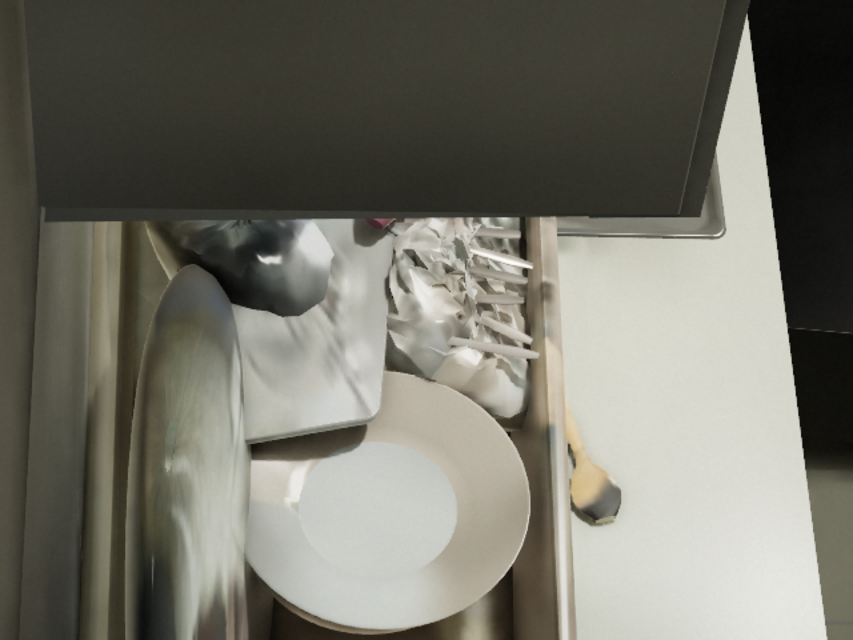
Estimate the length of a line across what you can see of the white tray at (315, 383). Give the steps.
Real size ≈ 11.7 cm
Edge pixels: (237, 331), (387, 331)
Size in the image = 387 - 237 = 150 px
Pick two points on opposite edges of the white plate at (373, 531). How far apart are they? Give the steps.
Real size ≈ 22.3 cm
Edge pixels: (262, 579), (511, 442)
Size in the image = sqrt((511 - 262)^2 + (579 - 442)^2) = 284 px
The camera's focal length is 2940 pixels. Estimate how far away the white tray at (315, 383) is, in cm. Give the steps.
Distance = focal length * real size / size in the image = 2940 * 11.7 / 150 = 229.3 cm
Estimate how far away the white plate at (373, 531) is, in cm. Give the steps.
Distance = focal length * real size / size in the image = 2940 * 22.3 / 284 = 230.9 cm
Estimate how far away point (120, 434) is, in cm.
231.9
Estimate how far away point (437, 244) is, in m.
2.304
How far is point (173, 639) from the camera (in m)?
1.980
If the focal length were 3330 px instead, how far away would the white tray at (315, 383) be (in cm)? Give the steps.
Distance = focal length * real size / size in the image = 3330 * 11.7 / 150 = 259.7 cm
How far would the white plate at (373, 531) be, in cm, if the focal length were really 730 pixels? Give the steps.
Distance = focal length * real size / size in the image = 730 * 22.3 / 284 = 57.3 cm
